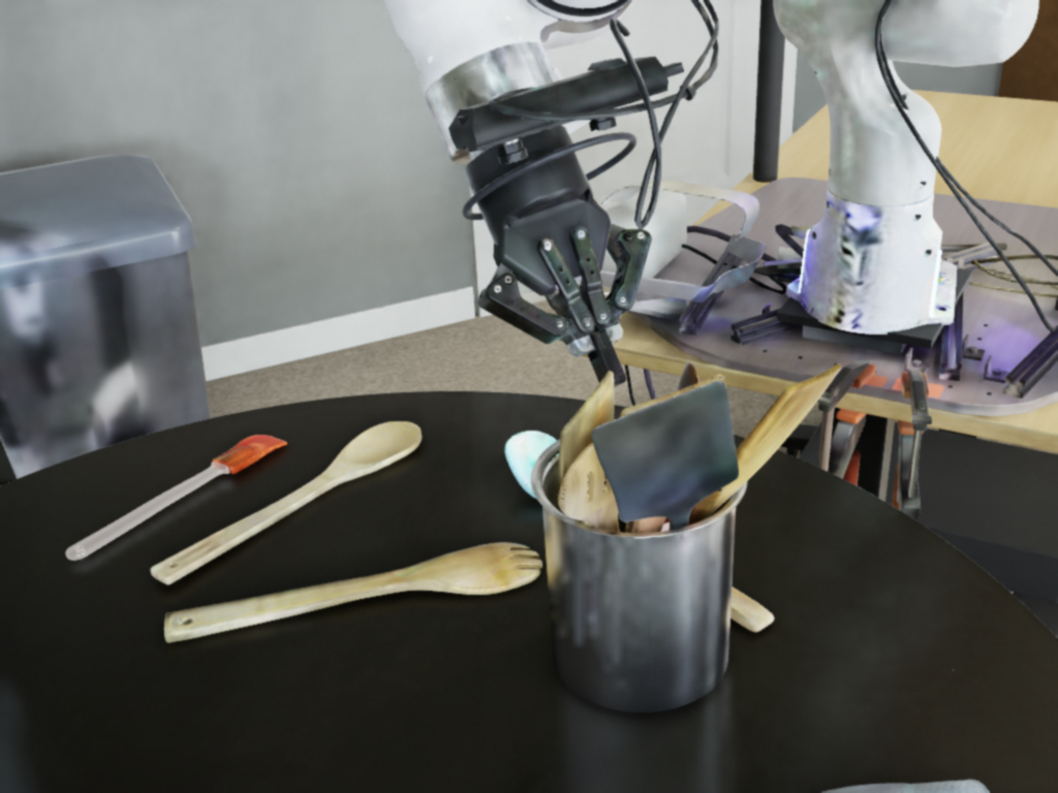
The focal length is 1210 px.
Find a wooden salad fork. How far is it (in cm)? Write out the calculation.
Pixel: (471, 576)
Edges: (164, 623), (541, 560)
Apparent size = √((541 − 164)² + (623 − 560)²) = 382 px
True size ≈ 30.0 cm
Depth = focal length × true size ÷ apparent size = 1210 × 30.0 ÷ 382 = 95.0 cm
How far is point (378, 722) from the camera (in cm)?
84.5
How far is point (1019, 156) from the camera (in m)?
1.906
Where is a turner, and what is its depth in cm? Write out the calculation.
Pixel: (651, 464)
Edges: (610, 486), (734, 441)
Apparent size = √((734 − 610)² + (486 − 441)²) = 132 px
True size ≈ 7.6 cm
Depth = focal length × true size ÷ apparent size = 1210 × 7.6 ÷ 132 = 69.7 cm
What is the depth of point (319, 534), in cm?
104.8
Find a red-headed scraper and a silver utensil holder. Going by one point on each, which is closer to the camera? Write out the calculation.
Red-headed scraper: at (259, 449), depth ≈ 116.2 cm
Silver utensil holder: at (668, 585), depth ≈ 78.2 cm
Comparison: 78.2 < 116.2
Closer: silver utensil holder
